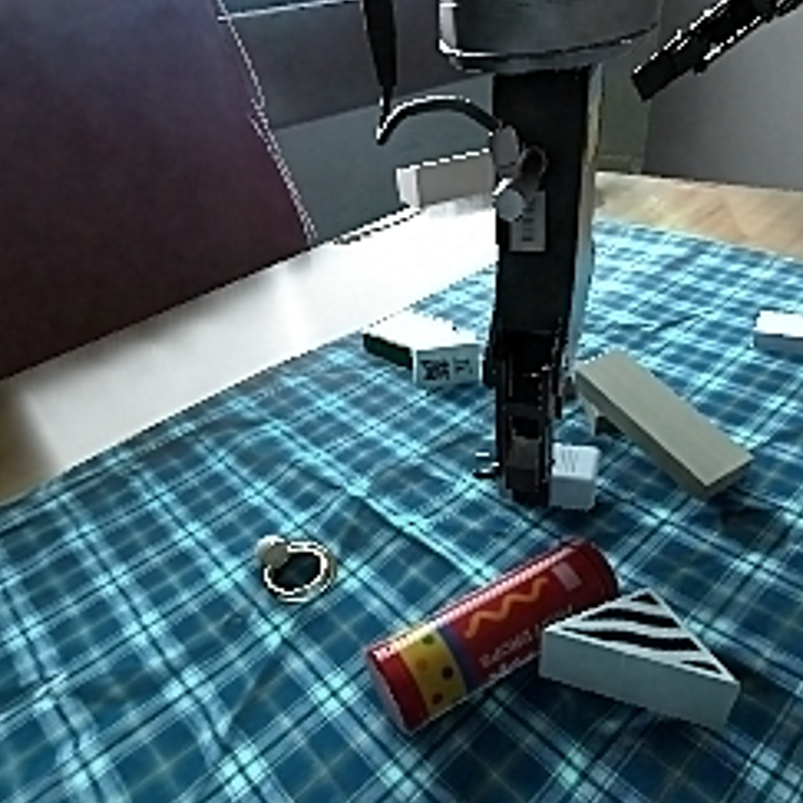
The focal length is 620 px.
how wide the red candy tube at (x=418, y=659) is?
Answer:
27 mm
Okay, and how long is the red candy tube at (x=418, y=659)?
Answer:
90 mm
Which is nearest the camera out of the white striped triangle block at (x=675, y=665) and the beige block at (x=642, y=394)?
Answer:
the white striped triangle block
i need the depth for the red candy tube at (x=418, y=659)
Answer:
191 mm
